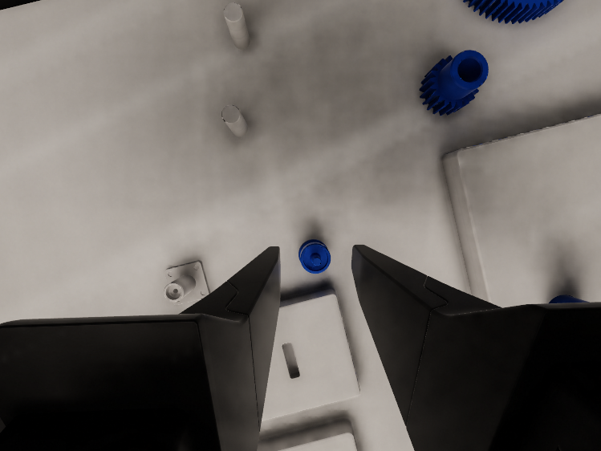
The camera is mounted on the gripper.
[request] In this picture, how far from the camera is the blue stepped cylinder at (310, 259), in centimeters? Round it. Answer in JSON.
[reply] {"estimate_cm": 12}
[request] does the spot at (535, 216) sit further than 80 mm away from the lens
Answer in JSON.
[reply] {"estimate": true}
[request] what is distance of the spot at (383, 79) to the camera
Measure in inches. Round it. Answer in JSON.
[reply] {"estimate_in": 5}
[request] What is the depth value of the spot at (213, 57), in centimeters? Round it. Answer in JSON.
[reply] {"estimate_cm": 13}
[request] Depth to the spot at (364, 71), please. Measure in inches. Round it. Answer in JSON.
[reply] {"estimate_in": 5}
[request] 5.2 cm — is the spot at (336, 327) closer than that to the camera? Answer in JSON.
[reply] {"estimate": false}
